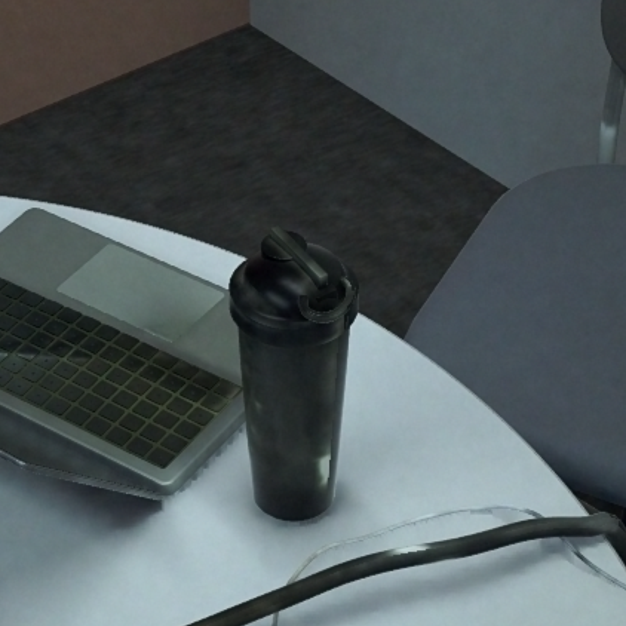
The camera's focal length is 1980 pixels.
**The black shaker bottle less wide than 0.42 feet? Format: JSON**
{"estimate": true}

**Depth of the black shaker bottle from the viewer? (in feet) Format: JSON**
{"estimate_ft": 4.5}

**What's the camera depth reading for the silver laptop? (in feet) Format: JSON**
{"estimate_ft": 5.2}

